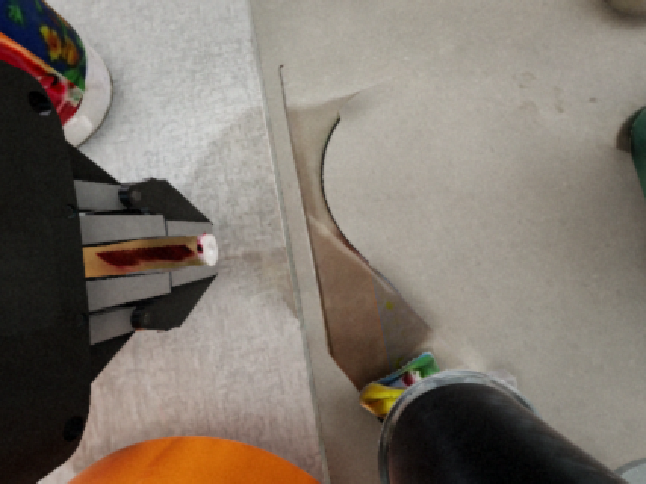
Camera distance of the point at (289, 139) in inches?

8.2 inches

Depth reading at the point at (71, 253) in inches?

2.8 inches

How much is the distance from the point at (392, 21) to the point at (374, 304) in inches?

7.5 inches

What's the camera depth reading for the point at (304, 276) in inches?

7.8 inches

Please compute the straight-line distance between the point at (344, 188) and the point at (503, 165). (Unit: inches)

4.0 inches

